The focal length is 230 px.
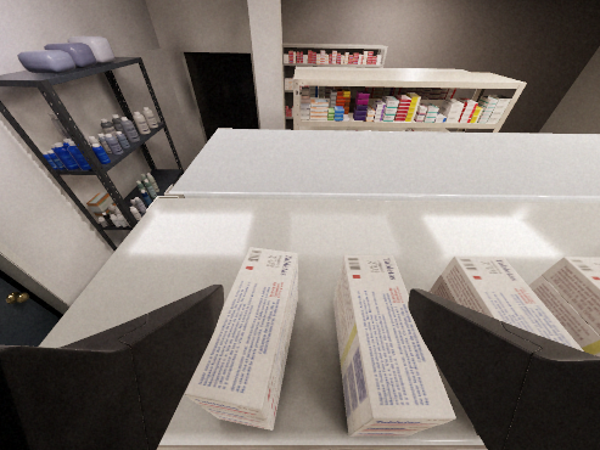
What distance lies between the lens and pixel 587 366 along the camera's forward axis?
0.044 meters

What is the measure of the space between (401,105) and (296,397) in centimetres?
146.7

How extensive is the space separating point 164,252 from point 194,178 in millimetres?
188

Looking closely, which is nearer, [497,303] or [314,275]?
[497,303]

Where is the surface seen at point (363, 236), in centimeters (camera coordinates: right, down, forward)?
(9.0, 1.6, 32.0)

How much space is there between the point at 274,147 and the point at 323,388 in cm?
48.4

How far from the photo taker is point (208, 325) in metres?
0.090

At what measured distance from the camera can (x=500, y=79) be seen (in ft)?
4.079

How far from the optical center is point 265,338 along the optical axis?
0.141m

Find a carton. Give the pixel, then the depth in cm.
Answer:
(218, 410), 13.9 cm

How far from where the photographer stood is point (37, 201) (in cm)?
132.5

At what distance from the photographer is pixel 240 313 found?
0.153 m

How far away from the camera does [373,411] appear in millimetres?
115

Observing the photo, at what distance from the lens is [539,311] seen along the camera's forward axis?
0.509 ft

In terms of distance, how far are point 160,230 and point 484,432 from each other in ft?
1.208

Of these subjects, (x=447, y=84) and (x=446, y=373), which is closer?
(x=446, y=373)

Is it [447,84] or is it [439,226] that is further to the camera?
[447,84]

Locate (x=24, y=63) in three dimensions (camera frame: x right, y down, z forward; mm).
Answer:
(-1326, -779, 1114)
